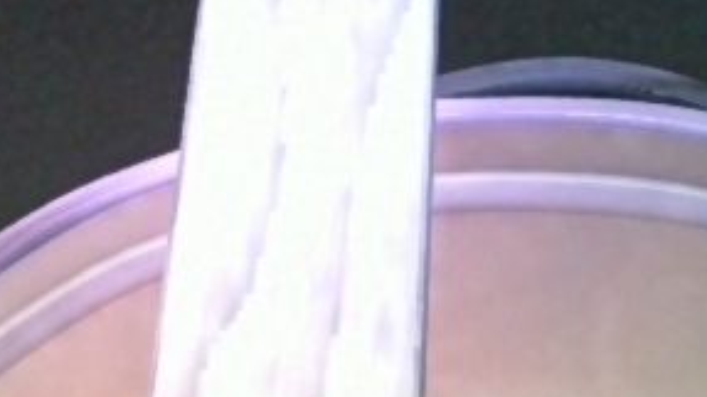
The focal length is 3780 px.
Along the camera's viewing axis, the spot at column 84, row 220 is 32.4 cm out.
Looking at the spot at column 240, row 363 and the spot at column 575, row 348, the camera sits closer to the spot at column 240, row 363.
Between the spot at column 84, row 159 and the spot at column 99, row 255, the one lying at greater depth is the spot at column 84, row 159.
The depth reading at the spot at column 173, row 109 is 43.1 cm.
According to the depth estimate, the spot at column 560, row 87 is 35.2 cm from the camera.
